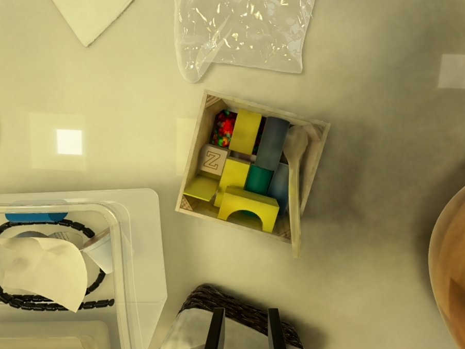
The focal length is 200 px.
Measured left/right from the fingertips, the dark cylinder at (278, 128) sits 4 centimetres to the right.
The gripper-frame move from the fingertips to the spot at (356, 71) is 14 centimetres to the right, 22 centimetres up and 11 centimetres forward.
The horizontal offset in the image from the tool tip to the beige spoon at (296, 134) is 6 centimetres to the right.
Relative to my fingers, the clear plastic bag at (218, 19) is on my left.
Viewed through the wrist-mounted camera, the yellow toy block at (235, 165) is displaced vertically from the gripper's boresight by 10 centimetres up.
